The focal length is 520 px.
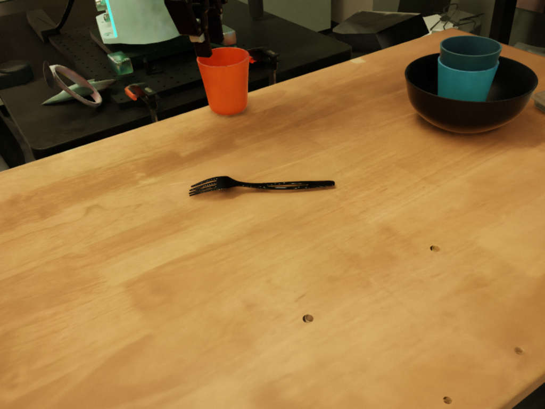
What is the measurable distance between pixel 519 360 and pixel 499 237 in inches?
6.09

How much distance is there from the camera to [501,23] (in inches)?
78.08

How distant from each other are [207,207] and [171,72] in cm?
40.6

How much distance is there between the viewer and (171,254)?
0.547 meters

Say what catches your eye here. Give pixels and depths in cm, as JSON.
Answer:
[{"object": "black bowl", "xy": [465, 116], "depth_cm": 66.0}, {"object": "black utensil", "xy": [225, 182], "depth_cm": 62.6}, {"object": "orange cup", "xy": [224, 99], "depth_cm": 77.0}, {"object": "dark teal cup", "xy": [464, 49], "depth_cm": 72.0}]

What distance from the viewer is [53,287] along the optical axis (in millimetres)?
517

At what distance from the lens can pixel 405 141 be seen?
2.316 ft

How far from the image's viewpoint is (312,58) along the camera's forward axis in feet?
3.178

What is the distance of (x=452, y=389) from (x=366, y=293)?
0.381 feet

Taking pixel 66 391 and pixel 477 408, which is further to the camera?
pixel 66 391

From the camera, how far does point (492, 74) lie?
26.66 inches

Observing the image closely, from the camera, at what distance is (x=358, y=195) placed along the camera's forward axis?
2.012 feet

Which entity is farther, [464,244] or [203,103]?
[203,103]

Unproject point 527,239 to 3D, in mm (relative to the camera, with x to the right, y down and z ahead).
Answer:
(264, 36, 535)

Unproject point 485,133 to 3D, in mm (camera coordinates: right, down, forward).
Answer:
(292, -97, 710)

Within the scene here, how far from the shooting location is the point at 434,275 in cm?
50.3

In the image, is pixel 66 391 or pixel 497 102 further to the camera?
pixel 497 102

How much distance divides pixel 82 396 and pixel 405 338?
270 millimetres
